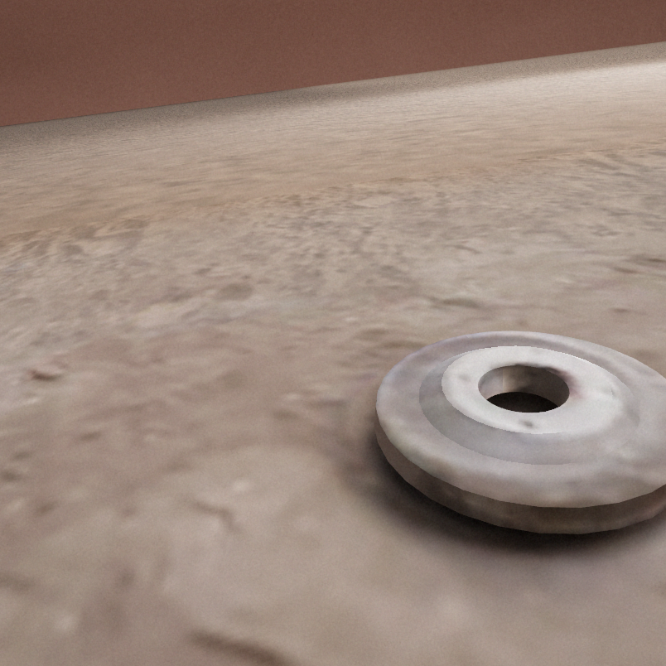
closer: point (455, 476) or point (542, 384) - point (455, 476)
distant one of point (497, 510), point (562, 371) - point (562, 371)
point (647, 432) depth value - 4 in
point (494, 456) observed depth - 3 in
